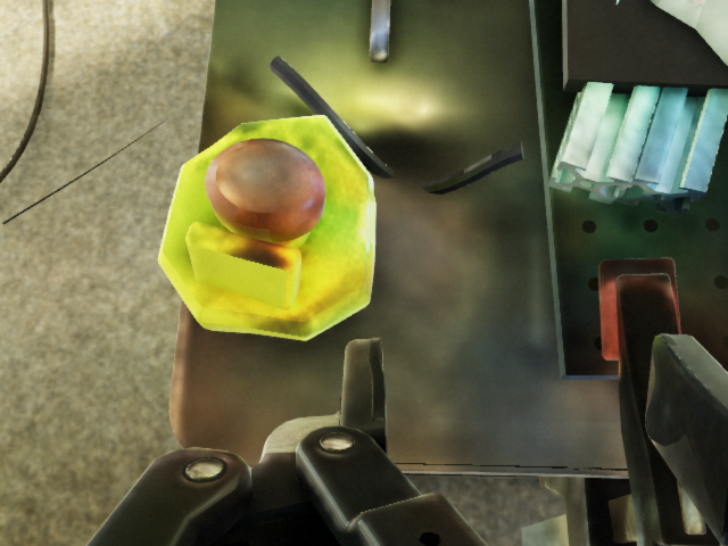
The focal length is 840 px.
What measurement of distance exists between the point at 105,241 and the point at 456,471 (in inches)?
37.59

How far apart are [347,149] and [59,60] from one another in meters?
1.119

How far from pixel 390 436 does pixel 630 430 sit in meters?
0.095

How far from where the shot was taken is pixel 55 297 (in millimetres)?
1176

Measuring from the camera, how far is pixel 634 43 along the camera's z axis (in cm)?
35.1

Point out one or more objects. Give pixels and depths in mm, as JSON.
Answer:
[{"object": "grey bar", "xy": [379, 34], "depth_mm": 394}]

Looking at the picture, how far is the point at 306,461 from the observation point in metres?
0.113

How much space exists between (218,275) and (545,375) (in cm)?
14.7

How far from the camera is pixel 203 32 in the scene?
1.301m

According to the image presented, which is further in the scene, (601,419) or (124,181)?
(124,181)

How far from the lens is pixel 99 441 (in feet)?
3.648

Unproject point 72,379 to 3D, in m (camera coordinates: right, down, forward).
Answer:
(-0.395, 0.144, 1.139)

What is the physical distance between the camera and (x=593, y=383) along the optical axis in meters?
0.352

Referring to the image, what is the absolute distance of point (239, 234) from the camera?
0.282m

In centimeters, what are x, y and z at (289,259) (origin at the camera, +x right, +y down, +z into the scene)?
(-2.5, -0.4, 28.3)

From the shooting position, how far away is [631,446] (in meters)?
0.313

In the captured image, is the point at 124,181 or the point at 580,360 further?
the point at 124,181

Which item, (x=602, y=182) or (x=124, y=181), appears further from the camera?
(x=124, y=181)
